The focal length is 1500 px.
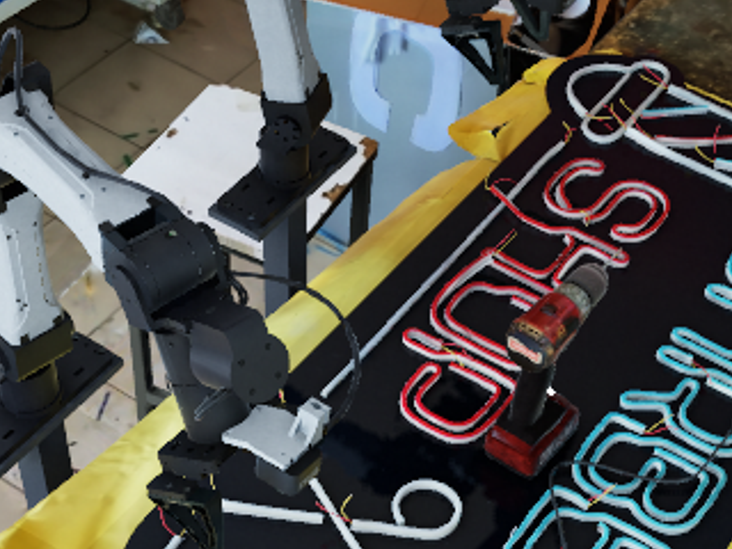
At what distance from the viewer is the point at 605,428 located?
1.663 meters

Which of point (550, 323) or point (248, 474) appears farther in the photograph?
point (248, 474)

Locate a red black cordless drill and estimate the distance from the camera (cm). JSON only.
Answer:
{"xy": [527, 417], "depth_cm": 155.5}

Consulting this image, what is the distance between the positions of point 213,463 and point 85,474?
442mm

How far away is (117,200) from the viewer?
1.224 m

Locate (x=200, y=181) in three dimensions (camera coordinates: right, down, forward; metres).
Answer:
(-0.247, -0.137, 2.262)

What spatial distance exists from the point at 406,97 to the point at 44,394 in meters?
1.404

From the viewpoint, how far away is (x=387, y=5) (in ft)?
8.815

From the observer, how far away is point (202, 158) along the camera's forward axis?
2299mm

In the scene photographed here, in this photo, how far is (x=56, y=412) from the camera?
5.395 feet

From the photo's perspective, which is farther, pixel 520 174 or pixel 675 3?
pixel 675 3

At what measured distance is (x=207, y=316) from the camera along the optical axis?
1182 mm

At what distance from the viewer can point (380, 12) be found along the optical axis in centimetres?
267.1

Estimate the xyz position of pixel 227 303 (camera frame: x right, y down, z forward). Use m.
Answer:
(-0.109, 0.023, 1.194)

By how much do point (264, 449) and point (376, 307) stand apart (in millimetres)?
583

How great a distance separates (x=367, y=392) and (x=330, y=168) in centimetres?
37.4

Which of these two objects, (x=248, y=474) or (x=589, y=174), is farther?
(x=589, y=174)

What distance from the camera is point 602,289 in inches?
60.34
